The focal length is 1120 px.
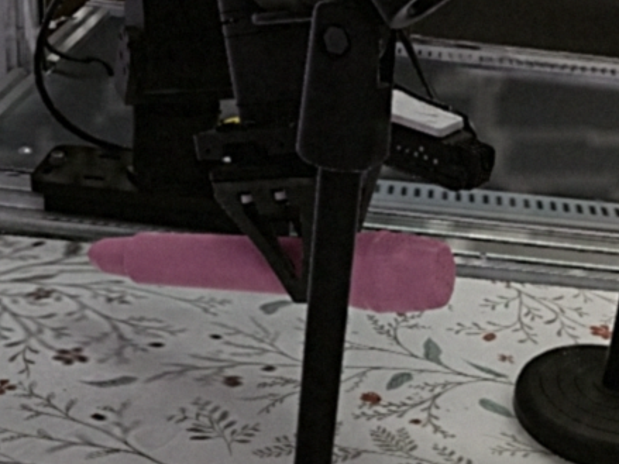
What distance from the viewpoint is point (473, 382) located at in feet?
2.223

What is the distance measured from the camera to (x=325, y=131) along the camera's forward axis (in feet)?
0.947

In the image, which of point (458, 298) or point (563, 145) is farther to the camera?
point (563, 145)

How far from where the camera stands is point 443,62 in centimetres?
120.9

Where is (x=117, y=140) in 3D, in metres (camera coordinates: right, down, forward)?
(-0.161, -0.078, 0.965)

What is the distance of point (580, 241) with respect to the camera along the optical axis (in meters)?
0.857

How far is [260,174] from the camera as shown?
0.594 m

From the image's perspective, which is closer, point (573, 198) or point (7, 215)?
point (7, 215)

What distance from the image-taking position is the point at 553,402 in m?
0.629

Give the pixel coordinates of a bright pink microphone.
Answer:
(205,254)

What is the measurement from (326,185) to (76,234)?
56.3 cm

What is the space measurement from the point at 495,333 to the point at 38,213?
347mm

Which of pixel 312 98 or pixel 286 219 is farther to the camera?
pixel 286 219

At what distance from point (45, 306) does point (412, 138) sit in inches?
11.26

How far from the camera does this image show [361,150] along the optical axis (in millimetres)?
290

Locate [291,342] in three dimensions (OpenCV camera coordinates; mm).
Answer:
(-11, 69, 708)

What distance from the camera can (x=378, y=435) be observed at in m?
0.627

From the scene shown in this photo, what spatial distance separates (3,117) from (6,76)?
0.086 metres
